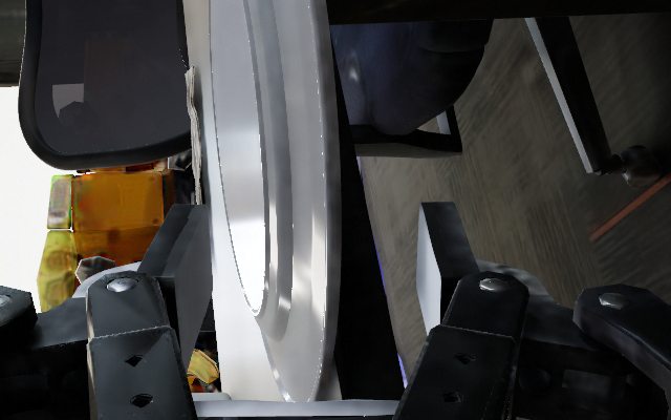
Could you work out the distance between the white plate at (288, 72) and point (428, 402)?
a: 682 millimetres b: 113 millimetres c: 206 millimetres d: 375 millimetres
b: 113 millimetres
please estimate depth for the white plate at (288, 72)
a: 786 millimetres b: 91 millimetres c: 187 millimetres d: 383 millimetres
c: 187 millimetres
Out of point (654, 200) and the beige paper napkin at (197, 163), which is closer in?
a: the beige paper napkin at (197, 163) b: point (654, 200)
a: the beige paper napkin at (197, 163)
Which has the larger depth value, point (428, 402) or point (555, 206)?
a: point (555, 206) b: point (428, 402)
a: point (555, 206)
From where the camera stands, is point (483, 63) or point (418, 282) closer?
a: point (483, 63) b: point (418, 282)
b: point (418, 282)
